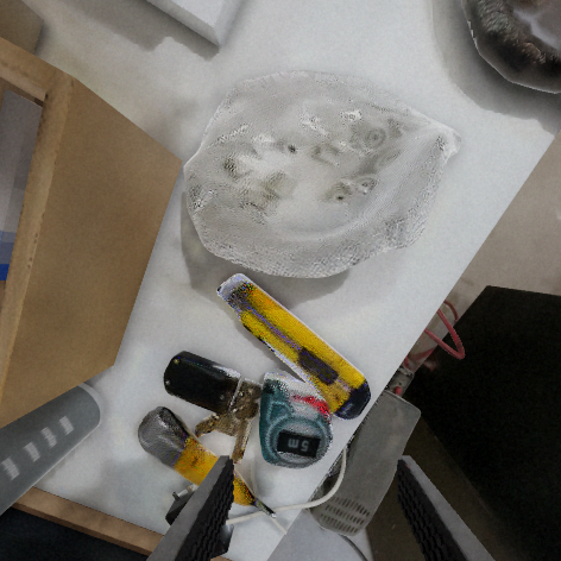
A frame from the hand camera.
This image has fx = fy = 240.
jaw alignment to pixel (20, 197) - left by 188 mm, up by 154 mm
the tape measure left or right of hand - left
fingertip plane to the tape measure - 58 mm
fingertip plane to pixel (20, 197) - 30 mm
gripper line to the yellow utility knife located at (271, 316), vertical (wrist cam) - up by 77 mm
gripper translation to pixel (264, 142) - left by 31 mm, up by 188 mm, forward by 28 mm
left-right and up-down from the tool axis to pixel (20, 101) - left by 169 mm, up by 202 mm
